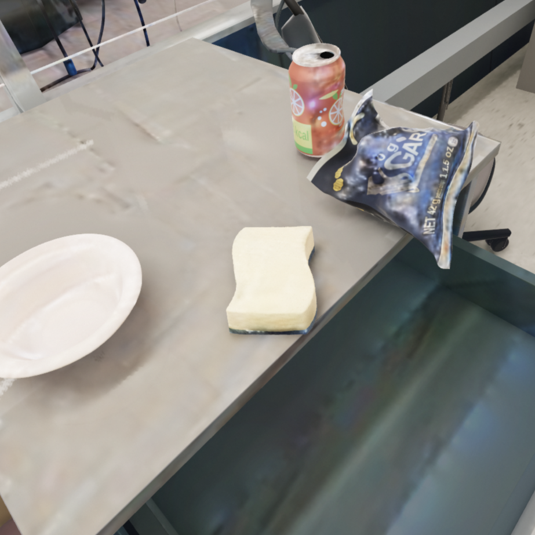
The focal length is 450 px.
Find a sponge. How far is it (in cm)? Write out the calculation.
Location: (285, 261)
Endpoints: (236, 281), (313, 280)
Size in pixels = √((313 - 236)² + (281 - 280)²) = 77 px
Actual size ≈ 6.9 cm
Distance = focal length · actual size / size in pixels = 450 · 6.9 / 77 = 40.3 cm
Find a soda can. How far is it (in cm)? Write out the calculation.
Location: (312, 134)
Endpoints: (316, 43), (316, 156)
Size in pixels = 156 - 43 = 113 px
Actual size ≈ 12.9 cm
Distance = focal length · actual size / size in pixels = 450 · 12.9 / 113 = 51.4 cm
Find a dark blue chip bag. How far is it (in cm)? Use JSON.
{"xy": [386, 162], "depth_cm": 41.7}
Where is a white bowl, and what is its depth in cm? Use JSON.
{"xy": [50, 284], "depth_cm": 42.9}
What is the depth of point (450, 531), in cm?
47.5
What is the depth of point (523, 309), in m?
0.61
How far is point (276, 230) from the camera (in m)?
0.44
